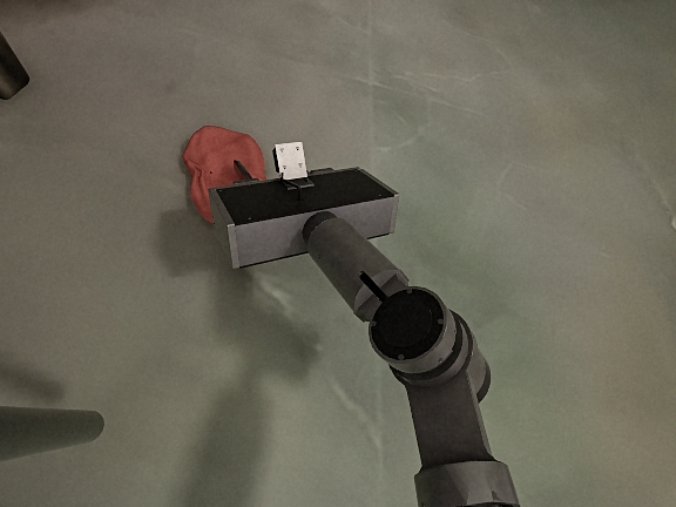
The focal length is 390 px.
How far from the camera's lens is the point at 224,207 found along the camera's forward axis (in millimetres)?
322

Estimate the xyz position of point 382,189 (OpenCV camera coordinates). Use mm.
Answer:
(41, -61, 366)

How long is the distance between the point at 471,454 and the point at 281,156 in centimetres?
28.4

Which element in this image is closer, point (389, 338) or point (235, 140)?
point (389, 338)

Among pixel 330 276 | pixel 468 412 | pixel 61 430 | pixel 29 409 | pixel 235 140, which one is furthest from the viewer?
pixel 235 140

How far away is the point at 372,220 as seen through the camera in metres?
0.361

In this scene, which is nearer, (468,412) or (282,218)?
(468,412)

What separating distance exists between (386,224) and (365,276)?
4.54 inches

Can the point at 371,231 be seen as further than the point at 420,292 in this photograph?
Yes

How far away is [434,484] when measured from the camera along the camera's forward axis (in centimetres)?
19.6

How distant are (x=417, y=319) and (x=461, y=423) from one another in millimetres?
63

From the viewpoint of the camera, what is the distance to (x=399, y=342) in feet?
0.742

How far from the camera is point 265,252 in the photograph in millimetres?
325

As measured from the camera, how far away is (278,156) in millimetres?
364

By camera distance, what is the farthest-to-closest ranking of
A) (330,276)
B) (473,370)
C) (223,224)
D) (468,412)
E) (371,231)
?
(371,231) → (223,224) → (330,276) → (473,370) → (468,412)

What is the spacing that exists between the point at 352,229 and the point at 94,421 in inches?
8.34

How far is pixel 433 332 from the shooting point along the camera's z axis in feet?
0.724

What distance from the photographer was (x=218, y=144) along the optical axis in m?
0.491

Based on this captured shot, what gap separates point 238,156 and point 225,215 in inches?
8.26

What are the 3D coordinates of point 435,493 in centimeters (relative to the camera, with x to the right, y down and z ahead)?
(4.9, 11.9, 19.3)

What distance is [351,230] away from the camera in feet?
0.976

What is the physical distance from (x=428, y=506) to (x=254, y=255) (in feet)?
0.699

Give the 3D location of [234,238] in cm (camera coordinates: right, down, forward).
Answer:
(-8.3, -1.2, 30.5)
